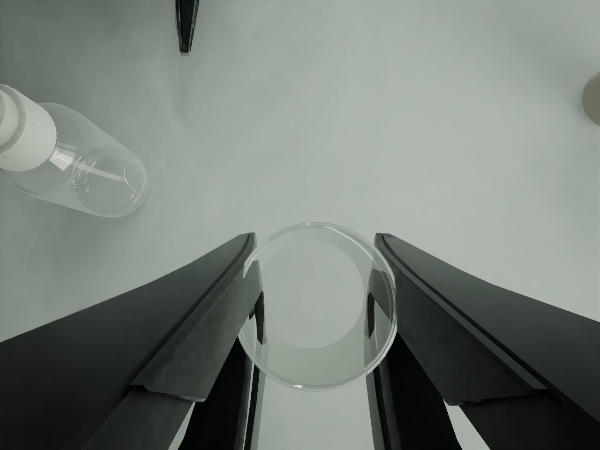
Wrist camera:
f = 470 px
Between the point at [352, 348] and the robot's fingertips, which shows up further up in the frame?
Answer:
In the frame, the robot's fingertips appear further up.
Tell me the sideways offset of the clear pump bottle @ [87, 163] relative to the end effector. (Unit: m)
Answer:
Roughly 0.072 meters left for the clear pump bottle @ [87, 163].
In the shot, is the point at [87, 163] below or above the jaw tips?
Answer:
In the shot, the point at [87, 163] is above the jaw tips.
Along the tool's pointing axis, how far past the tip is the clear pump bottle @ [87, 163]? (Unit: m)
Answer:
0.069 meters ahead.
